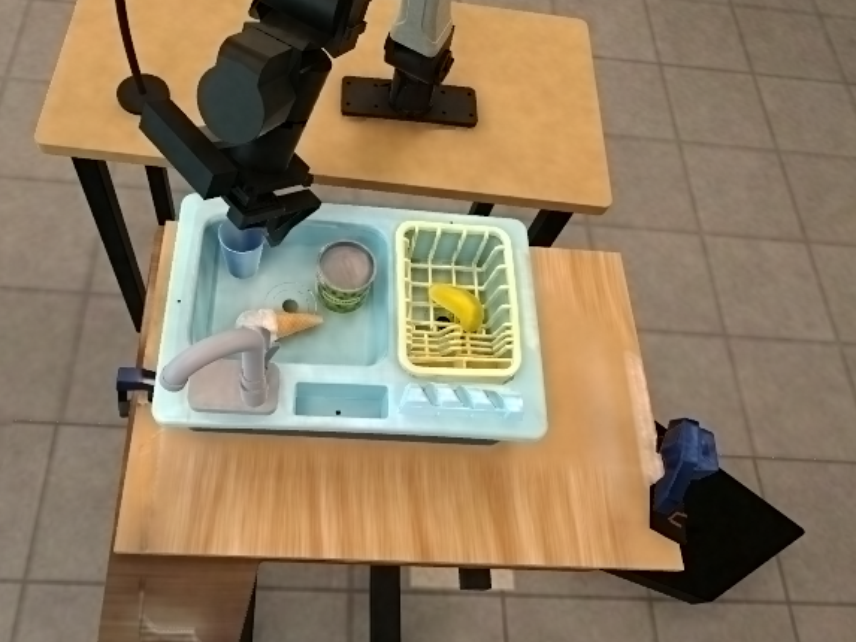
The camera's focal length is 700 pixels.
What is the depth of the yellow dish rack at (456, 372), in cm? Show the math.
Actual span ≈ 13.3 cm
Opposite edges: (395, 303), (516, 303)
Apparent span = 516 - 395 = 121 px
Distance from the camera = focal length × actual span / apparent span = 700 × 13.3 / 121 = 76.9 cm
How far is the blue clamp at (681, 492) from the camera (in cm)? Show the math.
Actual span ≈ 13.3 cm
Opposite edges: (676, 541), (691, 419)
Apparent span = √((691 - 676)² + (541 - 419)²) = 123 px
Distance from the camera = focal length × actual span / apparent span = 700 × 13.3 / 123 = 75.7 cm
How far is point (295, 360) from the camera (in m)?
0.77
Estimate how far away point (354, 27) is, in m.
0.52
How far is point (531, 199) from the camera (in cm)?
97.8
